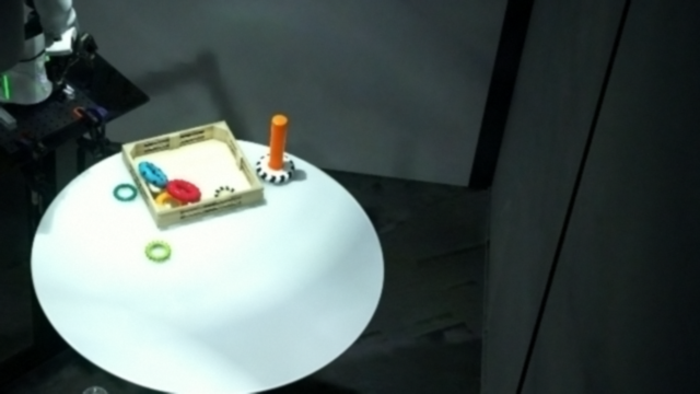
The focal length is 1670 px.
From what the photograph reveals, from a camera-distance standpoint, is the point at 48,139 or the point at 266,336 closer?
the point at 266,336

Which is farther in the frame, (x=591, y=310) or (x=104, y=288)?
(x=104, y=288)

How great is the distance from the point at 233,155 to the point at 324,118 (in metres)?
1.44

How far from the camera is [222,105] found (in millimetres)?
5984

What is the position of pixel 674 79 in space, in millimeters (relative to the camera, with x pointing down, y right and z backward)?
(-218, 602, -3091)

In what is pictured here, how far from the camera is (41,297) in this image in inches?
163.80

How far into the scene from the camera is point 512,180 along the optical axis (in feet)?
18.03

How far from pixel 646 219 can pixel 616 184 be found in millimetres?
388

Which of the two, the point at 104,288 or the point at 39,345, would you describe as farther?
the point at 39,345

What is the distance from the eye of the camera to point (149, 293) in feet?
13.79

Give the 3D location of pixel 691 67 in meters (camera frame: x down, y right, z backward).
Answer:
(-0.230, 0.606, -2.952)

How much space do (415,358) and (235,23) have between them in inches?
51.13

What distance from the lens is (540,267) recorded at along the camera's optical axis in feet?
14.87

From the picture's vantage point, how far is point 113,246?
430.5 centimetres

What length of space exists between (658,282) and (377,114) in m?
3.04

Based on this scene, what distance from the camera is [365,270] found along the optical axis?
433.2 cm

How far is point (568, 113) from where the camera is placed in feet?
14.43
